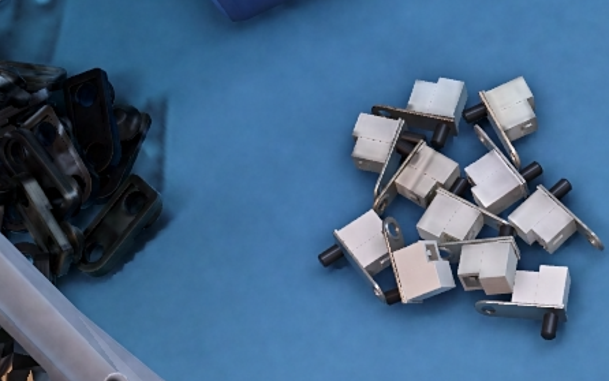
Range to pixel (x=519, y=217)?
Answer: 1.20 m, roughly.
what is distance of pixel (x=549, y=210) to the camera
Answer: It's about 1.20 m away.
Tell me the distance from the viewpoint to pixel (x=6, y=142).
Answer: It's 1.25 m away.
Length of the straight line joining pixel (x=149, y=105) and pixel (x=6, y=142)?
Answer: Around 0.07 m, point to point.
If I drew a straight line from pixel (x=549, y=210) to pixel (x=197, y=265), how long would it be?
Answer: approx 0.15 m
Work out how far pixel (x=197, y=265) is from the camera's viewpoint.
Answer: 1.24 m.
